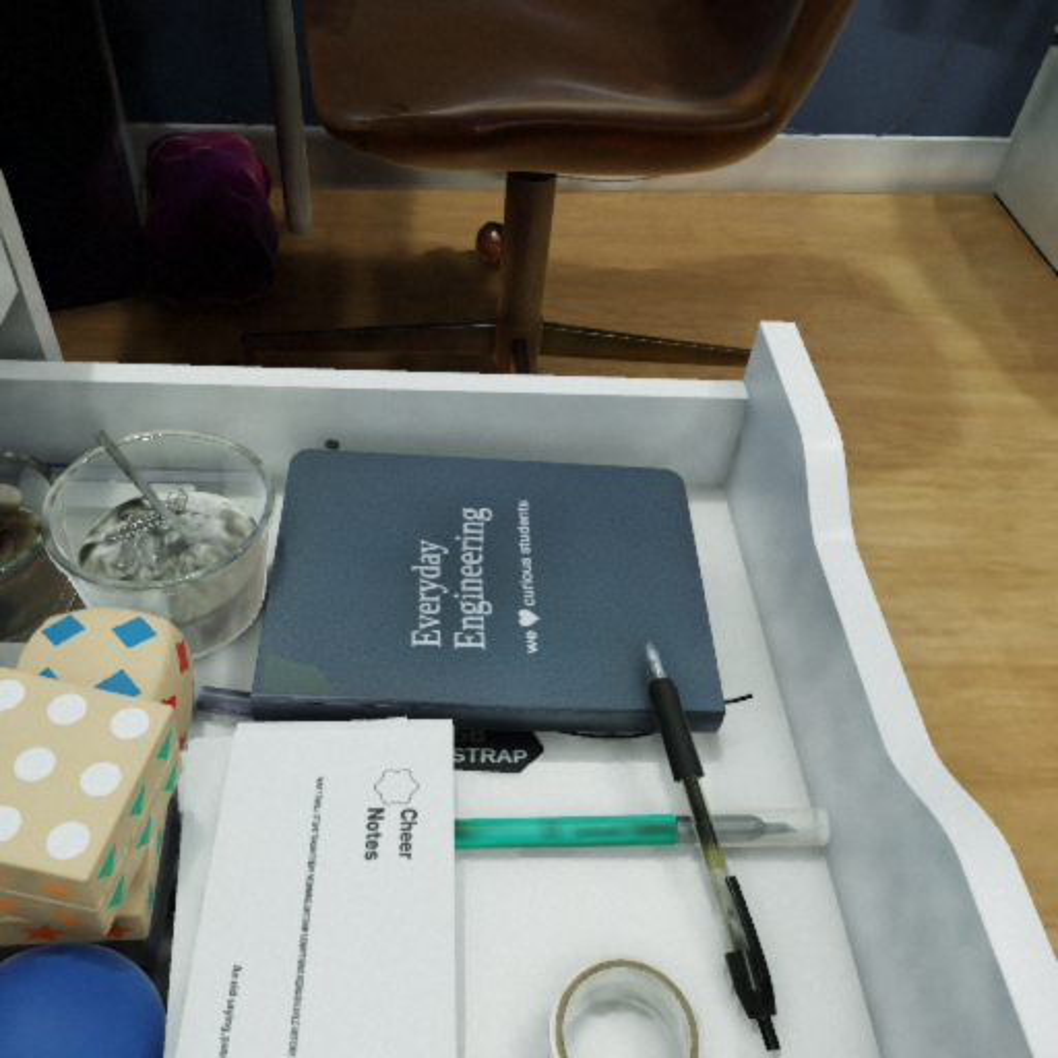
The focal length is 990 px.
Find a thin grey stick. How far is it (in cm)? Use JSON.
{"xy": [131, 474], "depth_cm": 39.5}
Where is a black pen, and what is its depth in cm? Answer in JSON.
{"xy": [749, 978], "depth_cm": 32.9}
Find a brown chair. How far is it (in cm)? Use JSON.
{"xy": [639, 114], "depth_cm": 79.2}
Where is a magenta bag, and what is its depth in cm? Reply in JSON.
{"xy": [203, 178], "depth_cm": 131.7}
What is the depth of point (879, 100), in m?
1.659
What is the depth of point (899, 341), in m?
1.472
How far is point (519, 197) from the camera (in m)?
1.056
